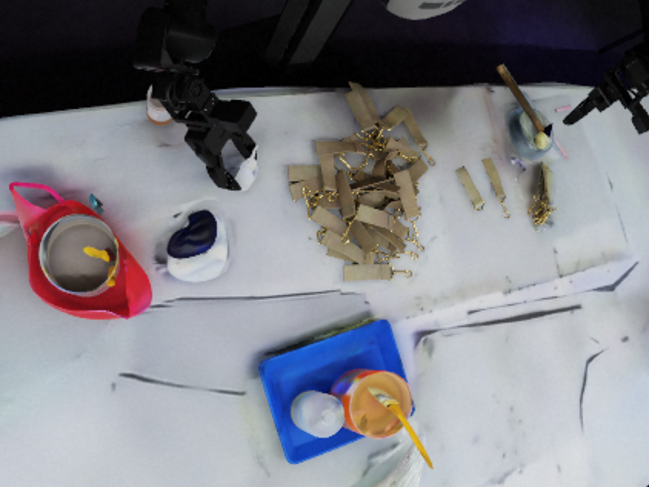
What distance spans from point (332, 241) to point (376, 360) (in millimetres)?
270

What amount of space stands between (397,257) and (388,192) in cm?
14.2

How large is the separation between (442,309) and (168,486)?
2.287ft

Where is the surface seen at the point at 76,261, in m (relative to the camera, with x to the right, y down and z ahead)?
(-0.455, 0.042, 0.875)

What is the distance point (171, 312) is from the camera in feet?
3.163

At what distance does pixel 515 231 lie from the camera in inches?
50.28

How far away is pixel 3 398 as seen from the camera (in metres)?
0.820

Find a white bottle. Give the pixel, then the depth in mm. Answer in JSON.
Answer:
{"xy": [309, 404], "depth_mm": 926}

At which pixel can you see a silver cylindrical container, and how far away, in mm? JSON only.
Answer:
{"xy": [54, 251], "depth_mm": 864}

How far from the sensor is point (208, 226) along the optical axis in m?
0.992

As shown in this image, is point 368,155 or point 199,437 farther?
point 368,155

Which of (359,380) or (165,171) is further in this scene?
(165,171)

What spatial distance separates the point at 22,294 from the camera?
0.869 metres

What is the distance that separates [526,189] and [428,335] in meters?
0.497

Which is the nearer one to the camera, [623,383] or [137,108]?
[137,108]

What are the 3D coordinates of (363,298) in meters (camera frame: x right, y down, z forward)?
(0.085, 0.119, 1.102)

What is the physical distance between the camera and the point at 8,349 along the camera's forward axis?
0.841 metres

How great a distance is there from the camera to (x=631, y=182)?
58.74 inches

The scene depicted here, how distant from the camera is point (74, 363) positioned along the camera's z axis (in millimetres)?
883
